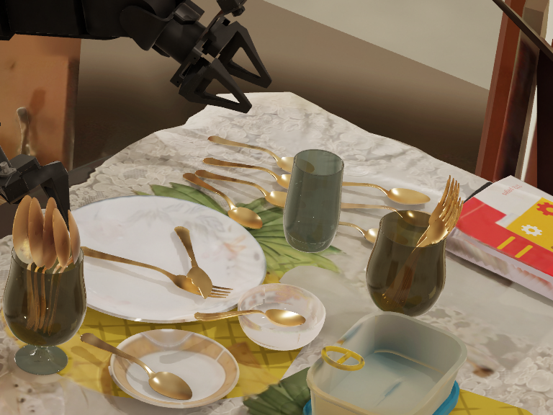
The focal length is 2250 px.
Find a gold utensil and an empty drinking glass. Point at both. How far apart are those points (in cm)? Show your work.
Gold utensil: at (92, 253), depth ≈ 265.1 cm
Empty drinking glass: at (320, 168), depth ≈ 272.3 cm
Gap across the image ≈ 28.8 cm
Depth gap = 272.3 − 265.1 = 7.2 cm
Straight-line distance = √(gap across the image² + depth gap²) = √(28.8² + 7.2²) = 29.7 cm
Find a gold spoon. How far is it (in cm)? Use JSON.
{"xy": [285, 183], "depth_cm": 284.9}
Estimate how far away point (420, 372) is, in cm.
250.7
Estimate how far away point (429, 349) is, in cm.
251.1
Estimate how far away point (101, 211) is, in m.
2.723
